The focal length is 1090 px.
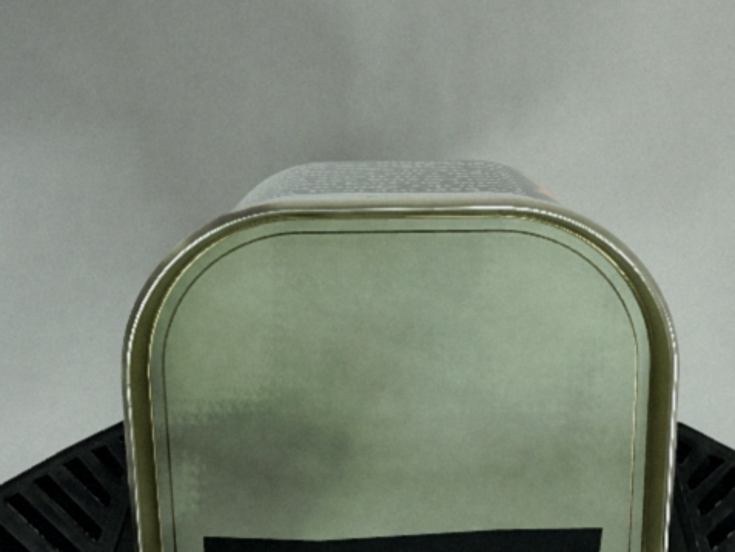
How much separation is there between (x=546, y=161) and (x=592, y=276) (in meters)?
0.10

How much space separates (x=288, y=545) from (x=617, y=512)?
3.5 centimetres

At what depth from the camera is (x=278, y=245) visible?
4.27 inches

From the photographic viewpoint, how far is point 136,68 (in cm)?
20.4

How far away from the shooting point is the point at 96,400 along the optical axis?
0.22m

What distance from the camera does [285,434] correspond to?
113mm

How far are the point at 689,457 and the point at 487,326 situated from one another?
39 millimetres

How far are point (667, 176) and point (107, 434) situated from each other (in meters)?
0.12

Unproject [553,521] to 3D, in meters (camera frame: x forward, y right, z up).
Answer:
(0.115, 0.020, -0.026)

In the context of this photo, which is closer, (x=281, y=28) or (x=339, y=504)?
(x=339, y=504)

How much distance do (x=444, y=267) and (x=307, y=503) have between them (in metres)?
0.03

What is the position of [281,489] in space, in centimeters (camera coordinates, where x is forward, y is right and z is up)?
(11.5, -0.9, -2.2)

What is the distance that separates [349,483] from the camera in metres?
0.11

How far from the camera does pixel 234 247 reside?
10.9cm

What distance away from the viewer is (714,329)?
0.21 m

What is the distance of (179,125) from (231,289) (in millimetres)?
104

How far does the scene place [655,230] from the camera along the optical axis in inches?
8.24

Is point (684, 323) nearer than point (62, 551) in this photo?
No

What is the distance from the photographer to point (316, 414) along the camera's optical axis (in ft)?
0.37

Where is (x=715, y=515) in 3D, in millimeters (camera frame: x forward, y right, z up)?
(122, 40, -27)

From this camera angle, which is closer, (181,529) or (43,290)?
(181,529)
